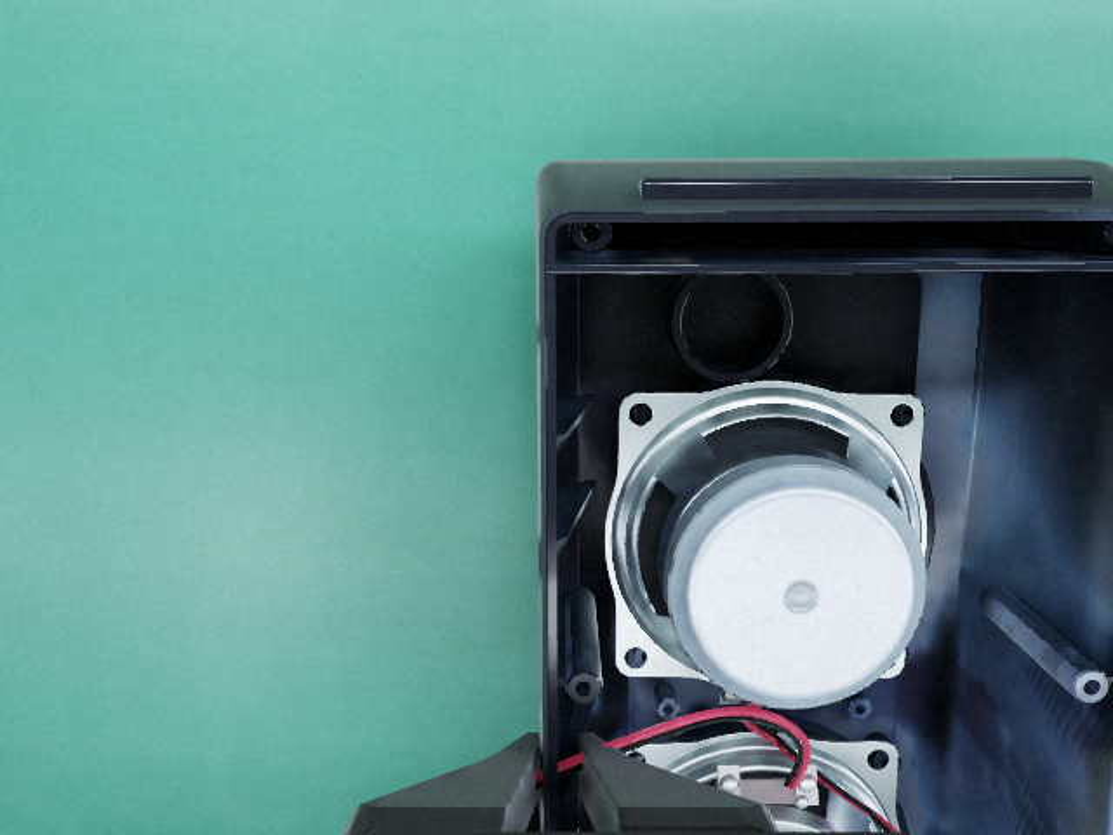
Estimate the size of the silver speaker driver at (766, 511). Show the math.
True size ≈ 6.3 cm
Edge pixels: (766, 381), (766, 705)
Apparent size = 705 - 381 = 324 px
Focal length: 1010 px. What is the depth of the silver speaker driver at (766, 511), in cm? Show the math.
Distance = focal length * true size / apparent size = 1010 * 6.3 / 324 = 19.6 cm
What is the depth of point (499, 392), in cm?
22.9
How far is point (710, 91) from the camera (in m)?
0.215
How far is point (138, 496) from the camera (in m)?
0.236
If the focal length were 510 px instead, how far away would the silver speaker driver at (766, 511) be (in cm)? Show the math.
Distance = focal length * true size / apparent size = 510 * 6.3 / 324 = 9.9 cm
